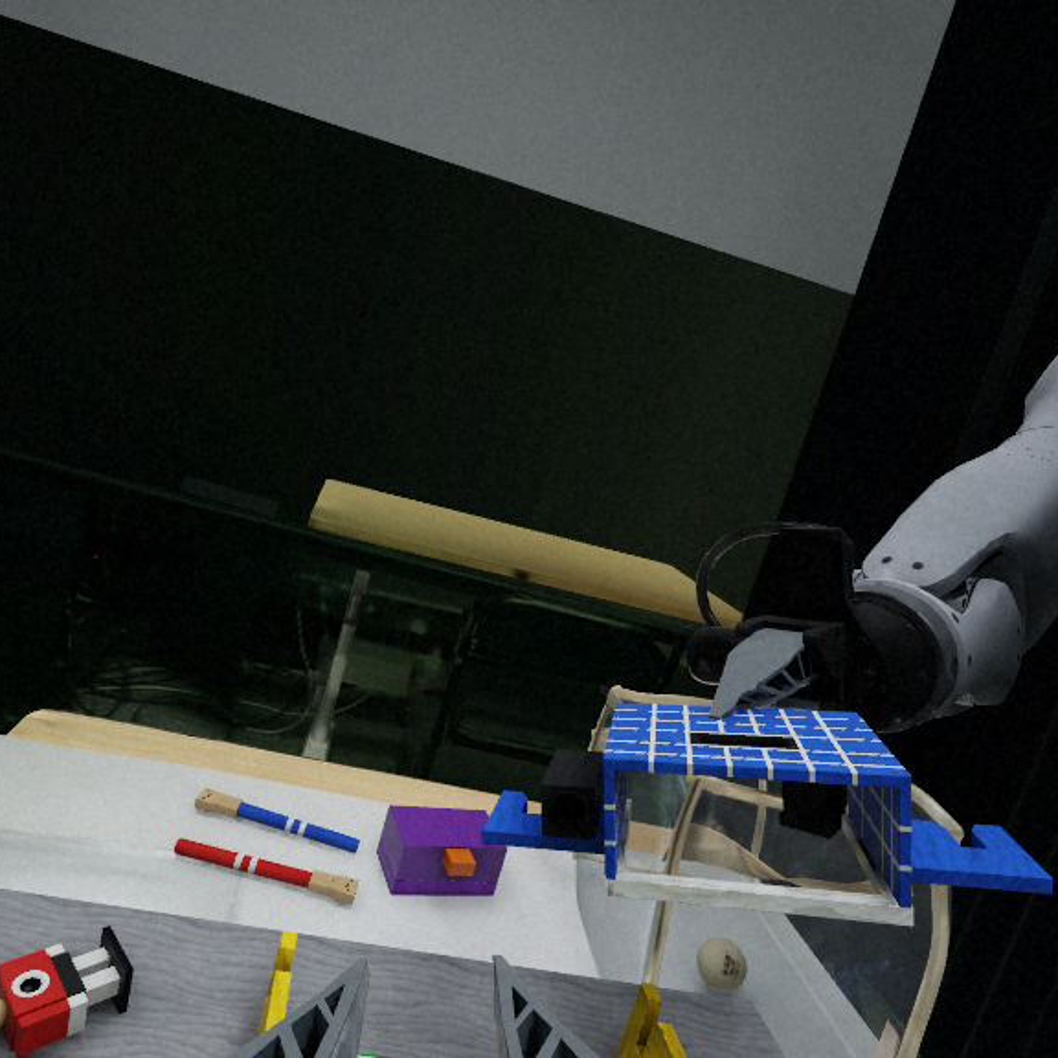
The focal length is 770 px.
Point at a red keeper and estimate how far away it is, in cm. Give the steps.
Position in the image: (41, 1016)
Edge pixels: (32, 953), (66, 1035)
Apparent span = sqrt((66 - 32)^2 + (1035 - 953)^2) = 89 px
Actual span ≈ 3.4 cm
Depth = focal length * actual span / apparent span = 770 * 3.4 / 89 = 29.4 cm
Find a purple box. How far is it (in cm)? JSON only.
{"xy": [454, 851], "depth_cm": 64.9}
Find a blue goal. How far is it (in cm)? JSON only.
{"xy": [875, 790], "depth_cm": 25.6}
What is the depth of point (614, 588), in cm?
176.6
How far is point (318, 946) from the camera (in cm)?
35.7
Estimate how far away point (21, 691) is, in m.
1.666
